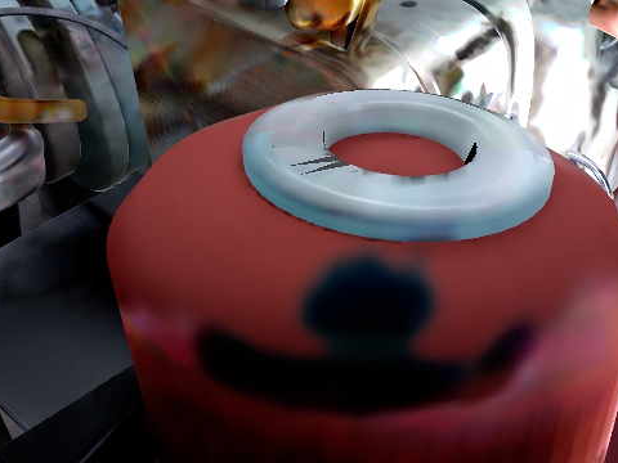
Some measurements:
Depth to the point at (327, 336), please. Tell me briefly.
Roughly 6.0 cm from the viewpoint.
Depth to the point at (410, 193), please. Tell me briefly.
Roughly 6.2 cm from the viewpoint.
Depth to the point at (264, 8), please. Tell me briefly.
Roughly 15.1 cm from the viewpoint.
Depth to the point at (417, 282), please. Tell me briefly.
Roughly 6.0 cm from the viewpoint.
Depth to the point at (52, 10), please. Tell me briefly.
Roughly 29.3 cm from the viewpoint.
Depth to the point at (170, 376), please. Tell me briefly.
Roughly 6.9 cm from the viewpoint.
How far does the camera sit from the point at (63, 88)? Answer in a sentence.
The camera is 32.3 cm from the point at (63, 88).
